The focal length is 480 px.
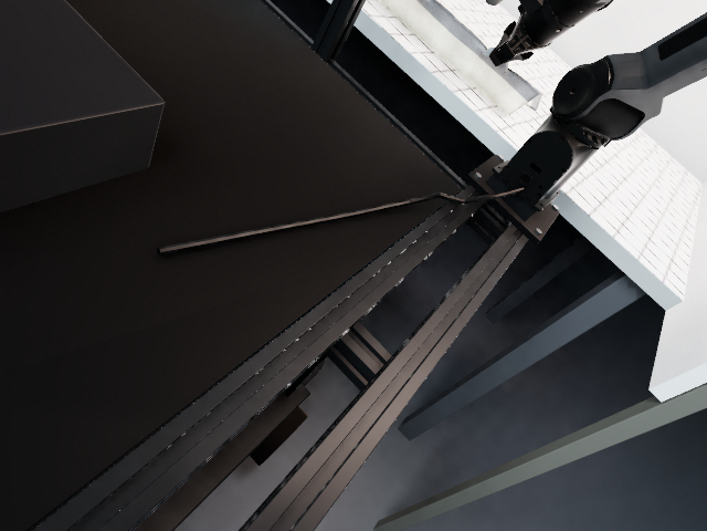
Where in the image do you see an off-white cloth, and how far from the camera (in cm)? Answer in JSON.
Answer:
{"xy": [467, 62], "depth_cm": 81.8}

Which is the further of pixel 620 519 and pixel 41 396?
pixel 620 519

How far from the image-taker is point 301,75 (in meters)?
0.628

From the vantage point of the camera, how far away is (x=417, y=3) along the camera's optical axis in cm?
81.1

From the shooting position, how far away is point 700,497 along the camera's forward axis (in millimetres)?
1684

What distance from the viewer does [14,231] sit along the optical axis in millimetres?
320

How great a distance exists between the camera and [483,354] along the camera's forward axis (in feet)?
5.200

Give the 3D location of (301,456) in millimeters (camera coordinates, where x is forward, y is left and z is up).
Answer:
(1082, 119, -433)

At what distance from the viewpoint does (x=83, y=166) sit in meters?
0.347

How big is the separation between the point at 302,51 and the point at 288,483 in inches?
22.83

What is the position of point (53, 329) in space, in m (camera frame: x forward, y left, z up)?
(0.295, 0.186, -0.039)

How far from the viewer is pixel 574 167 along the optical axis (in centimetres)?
57.9

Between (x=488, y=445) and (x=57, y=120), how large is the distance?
4.430 ft

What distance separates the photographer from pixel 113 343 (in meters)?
0.307

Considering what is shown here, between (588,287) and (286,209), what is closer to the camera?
(286,209)

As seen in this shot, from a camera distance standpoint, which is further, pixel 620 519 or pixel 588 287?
pixel 588 287

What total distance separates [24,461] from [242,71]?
0.463 meters

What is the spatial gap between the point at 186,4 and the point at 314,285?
42.5 cm
